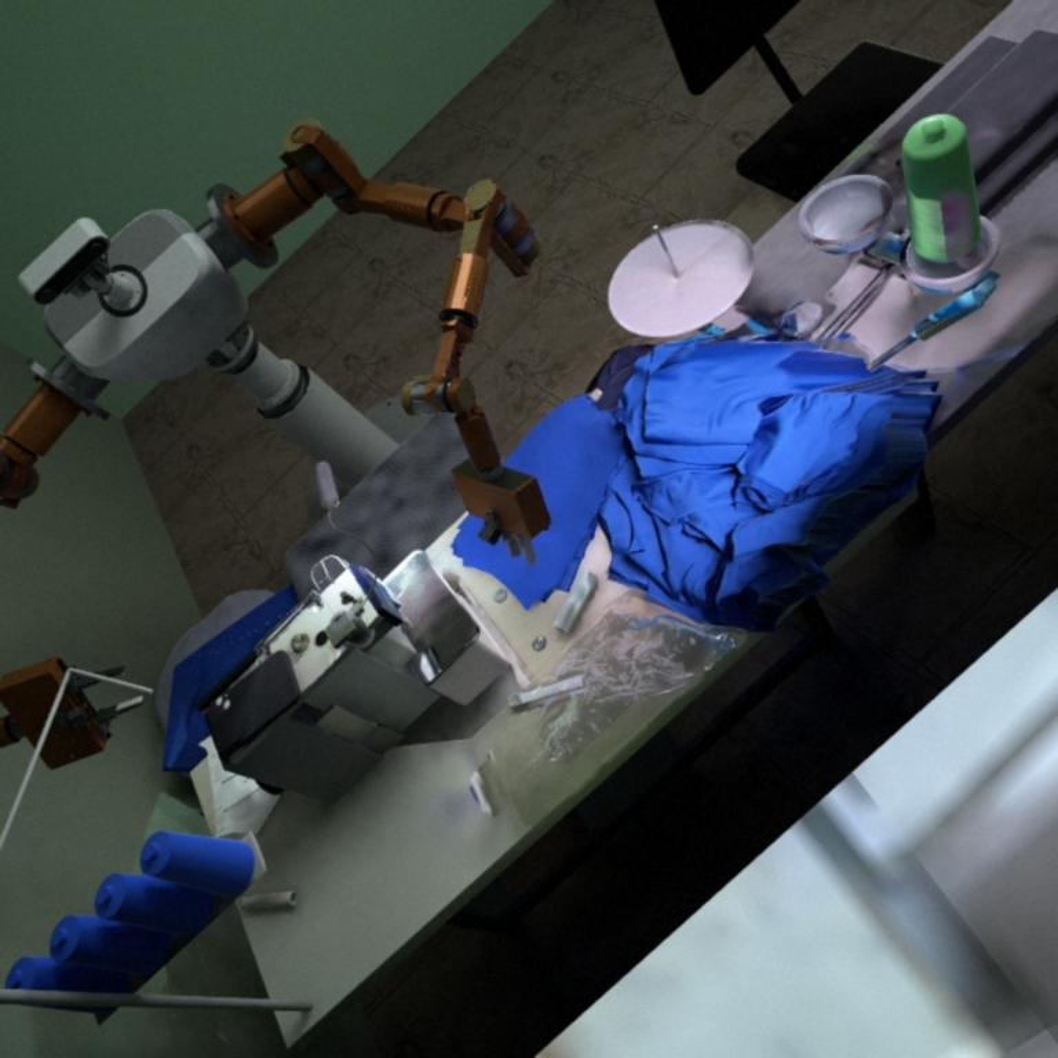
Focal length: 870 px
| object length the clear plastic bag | 0.3 m |
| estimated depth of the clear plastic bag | 1.3 m |
